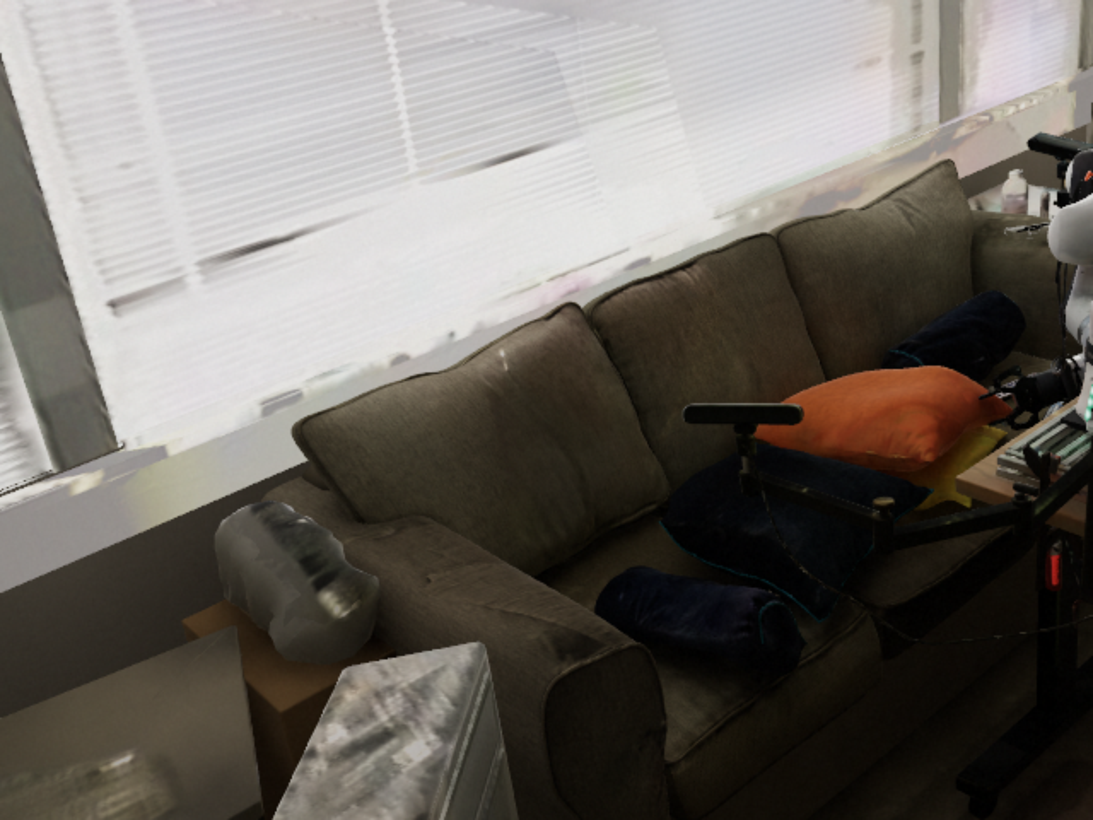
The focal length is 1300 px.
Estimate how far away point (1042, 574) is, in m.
2.216
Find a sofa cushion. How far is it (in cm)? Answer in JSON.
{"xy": [526, 448], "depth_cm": 258.5}
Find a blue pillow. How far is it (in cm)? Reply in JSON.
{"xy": [675, 605], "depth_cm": 234.3}
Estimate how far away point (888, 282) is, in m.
3.215
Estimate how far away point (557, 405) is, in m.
2.656
